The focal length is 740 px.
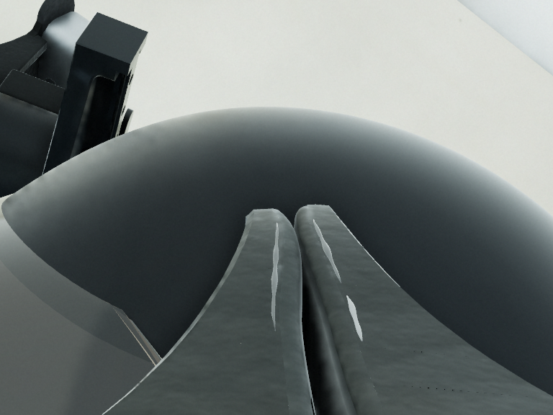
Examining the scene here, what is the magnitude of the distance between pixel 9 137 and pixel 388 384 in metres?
0.241

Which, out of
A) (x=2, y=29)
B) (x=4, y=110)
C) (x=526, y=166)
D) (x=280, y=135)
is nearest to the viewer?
(x=280, y=135)

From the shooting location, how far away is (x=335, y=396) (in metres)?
0.070

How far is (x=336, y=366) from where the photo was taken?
7.0 centimetres

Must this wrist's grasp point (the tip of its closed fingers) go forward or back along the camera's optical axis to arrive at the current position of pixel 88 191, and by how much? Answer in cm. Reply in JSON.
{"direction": "forward", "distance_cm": 2.9}

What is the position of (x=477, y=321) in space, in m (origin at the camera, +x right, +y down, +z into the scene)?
(0.035, 0.020, 0.133)

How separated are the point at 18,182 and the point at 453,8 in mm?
426

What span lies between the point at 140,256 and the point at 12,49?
22.6 cm

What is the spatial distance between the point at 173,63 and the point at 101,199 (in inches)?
17.73

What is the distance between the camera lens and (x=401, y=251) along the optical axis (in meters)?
0.136

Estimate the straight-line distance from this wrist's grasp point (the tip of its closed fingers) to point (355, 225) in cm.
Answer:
2.5

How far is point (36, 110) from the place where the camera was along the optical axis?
0.289 meters

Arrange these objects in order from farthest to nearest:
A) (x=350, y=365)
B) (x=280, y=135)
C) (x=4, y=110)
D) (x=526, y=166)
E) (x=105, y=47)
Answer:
1. (x=526, y=166)
2. (x=4, y=110)
3. (x=105, y=47)
4. (x=280, y=135)
5. (x=350, y=365)

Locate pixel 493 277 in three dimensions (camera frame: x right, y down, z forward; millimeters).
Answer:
(40, 13, 141)

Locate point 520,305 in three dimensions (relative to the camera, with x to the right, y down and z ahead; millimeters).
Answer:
(45, 18, 140)

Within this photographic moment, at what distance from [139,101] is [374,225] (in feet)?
1.473

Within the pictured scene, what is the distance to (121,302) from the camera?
0.122m

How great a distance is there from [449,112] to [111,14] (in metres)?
0.276

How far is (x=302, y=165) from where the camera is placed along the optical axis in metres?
0.146

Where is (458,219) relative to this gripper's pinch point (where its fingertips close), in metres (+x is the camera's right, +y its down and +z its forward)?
(0.033, -0.006, 0.033)

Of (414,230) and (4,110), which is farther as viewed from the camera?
(4,110)

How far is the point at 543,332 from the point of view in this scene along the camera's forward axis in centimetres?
13.9

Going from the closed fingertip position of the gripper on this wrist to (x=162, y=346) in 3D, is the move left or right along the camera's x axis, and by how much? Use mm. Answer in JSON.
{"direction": "left", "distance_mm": 20}

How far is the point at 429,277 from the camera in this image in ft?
0.441

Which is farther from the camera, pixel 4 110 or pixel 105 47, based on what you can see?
pixel 4 110

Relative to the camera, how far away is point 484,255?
14.4 cm

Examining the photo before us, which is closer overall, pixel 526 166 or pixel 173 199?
pixel 173 199
